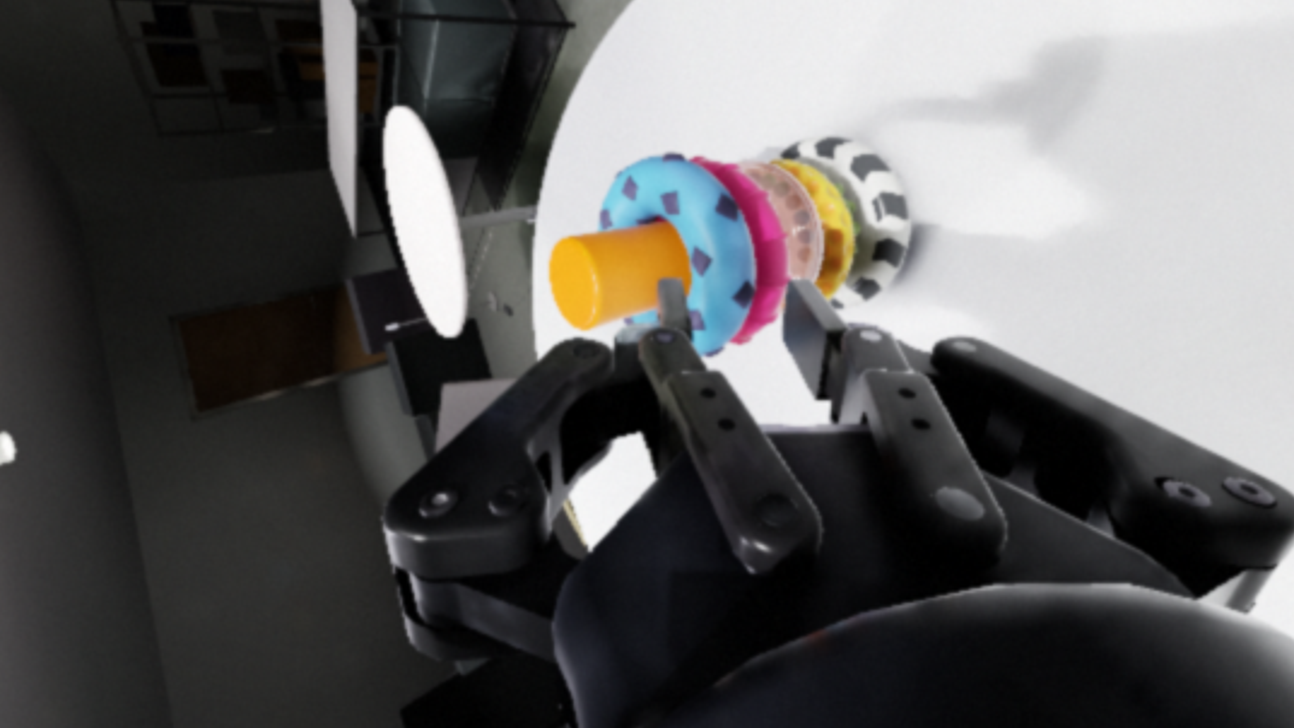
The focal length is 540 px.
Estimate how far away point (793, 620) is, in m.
0.065
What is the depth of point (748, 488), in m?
0.076
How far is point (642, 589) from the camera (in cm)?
6.8
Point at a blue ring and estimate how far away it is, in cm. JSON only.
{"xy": [697, 194], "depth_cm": 21.7}
